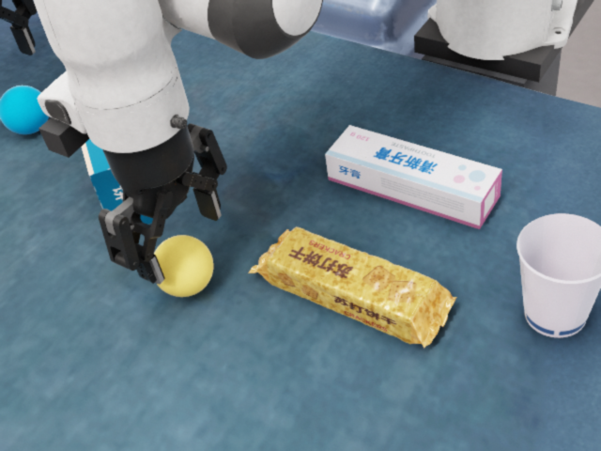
the gold cookie pack physical width: 64mm
the gold cookie pack end-to-end length: 197mm
